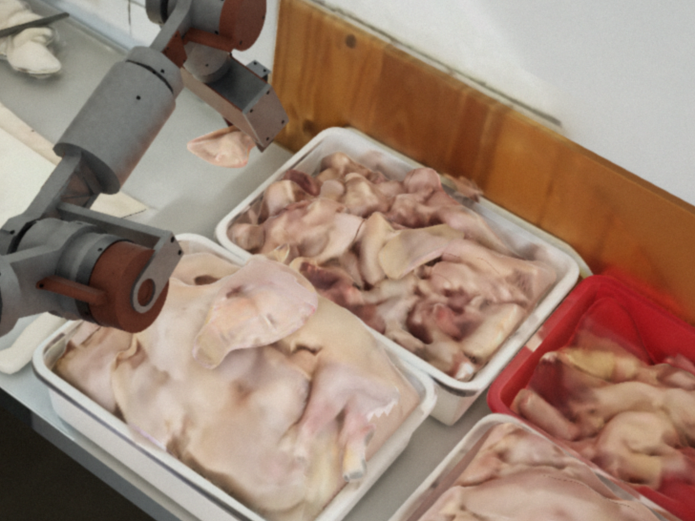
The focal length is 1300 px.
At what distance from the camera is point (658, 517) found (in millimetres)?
1351

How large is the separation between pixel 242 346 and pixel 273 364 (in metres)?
0.04

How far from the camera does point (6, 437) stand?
2483 millimetres

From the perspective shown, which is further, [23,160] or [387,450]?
[23,160]

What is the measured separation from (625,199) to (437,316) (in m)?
0.25

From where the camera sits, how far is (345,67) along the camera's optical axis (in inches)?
64.91

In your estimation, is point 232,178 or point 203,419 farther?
point 232,178

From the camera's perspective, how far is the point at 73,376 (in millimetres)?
1392

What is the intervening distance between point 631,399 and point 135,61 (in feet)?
2.26

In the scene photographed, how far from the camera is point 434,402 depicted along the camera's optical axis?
1.42 m

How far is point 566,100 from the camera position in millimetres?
1489

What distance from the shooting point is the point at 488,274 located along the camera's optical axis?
1.52 m

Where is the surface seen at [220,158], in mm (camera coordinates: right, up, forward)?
(-153, 122, 1557)

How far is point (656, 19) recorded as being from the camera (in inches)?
53.63

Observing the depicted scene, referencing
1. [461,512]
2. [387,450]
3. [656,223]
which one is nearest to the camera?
[461,512]

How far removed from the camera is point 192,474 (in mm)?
1313

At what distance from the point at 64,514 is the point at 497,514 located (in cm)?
131.6

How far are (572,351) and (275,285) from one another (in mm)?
389

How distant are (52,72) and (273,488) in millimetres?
805

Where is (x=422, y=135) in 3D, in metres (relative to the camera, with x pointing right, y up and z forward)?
(0.093, 0.157, 1.635)

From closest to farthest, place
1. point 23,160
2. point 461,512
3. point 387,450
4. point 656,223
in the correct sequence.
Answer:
point 461,512 → point 387,450 → point 656,223 → point 23,160

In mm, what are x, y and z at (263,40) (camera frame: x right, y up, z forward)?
(-111, 291, 1727)

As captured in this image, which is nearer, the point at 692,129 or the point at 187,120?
the point at 692,129
